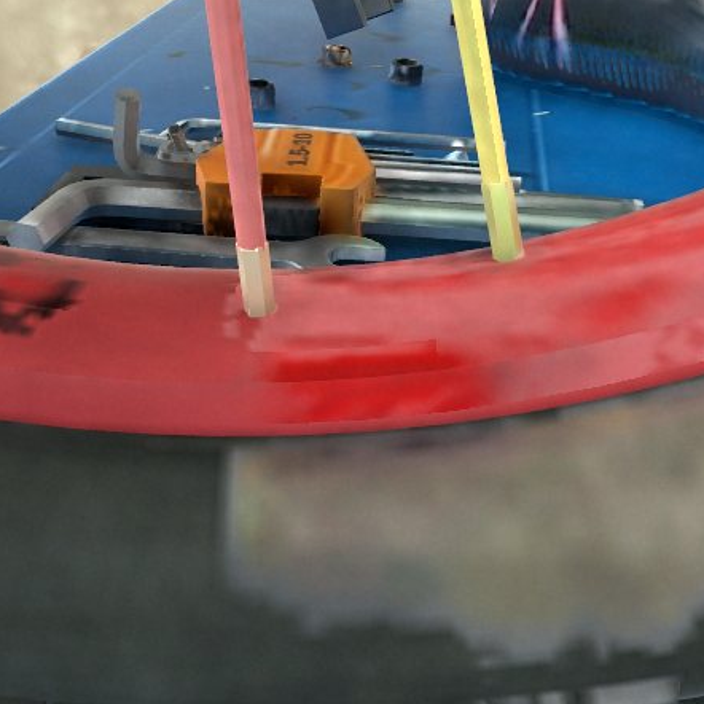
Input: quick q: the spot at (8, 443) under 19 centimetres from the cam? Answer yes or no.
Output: yes
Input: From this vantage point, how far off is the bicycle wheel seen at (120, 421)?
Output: 11.4 centimetres
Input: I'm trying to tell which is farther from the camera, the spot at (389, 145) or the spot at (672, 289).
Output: the spot at (389, 145)
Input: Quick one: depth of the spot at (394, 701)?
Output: 11.8 centimetres
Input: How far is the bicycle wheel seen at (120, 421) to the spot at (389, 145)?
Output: 25.6 centimetres
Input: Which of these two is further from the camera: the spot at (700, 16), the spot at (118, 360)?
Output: the spot at (700, 16)
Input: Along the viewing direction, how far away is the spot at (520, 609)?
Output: 11.0 centimetres
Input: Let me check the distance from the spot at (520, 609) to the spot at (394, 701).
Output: 2.0 centimetres
